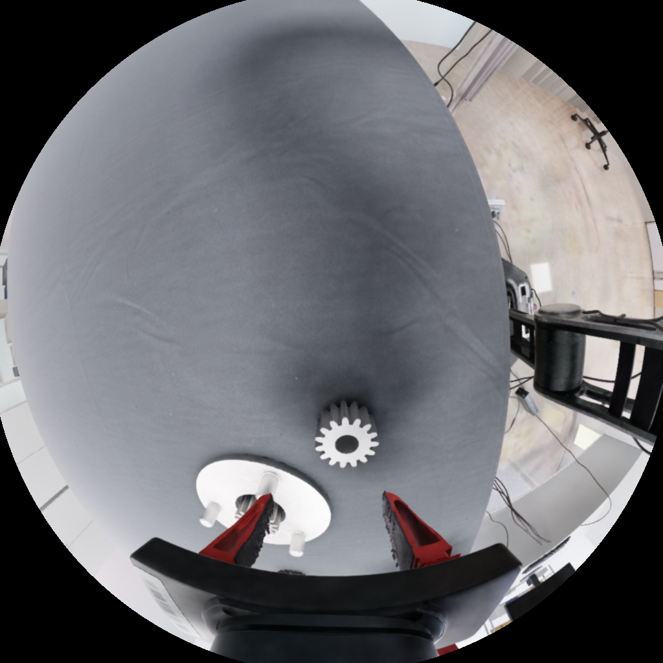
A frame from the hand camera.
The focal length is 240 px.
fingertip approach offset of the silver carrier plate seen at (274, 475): 6 cm
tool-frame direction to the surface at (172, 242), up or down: up
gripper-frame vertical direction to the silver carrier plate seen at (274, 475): down
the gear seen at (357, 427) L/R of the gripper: right
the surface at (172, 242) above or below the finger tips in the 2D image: above
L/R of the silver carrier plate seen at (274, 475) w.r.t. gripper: left
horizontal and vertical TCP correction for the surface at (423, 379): right: 7 cm and up: 6 cm
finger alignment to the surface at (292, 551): left: 4 cm and down: 11 cm
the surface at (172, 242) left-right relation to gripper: left
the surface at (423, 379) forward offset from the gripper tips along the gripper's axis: 4 cm
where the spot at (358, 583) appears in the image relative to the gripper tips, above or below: below
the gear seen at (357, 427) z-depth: 14 cm
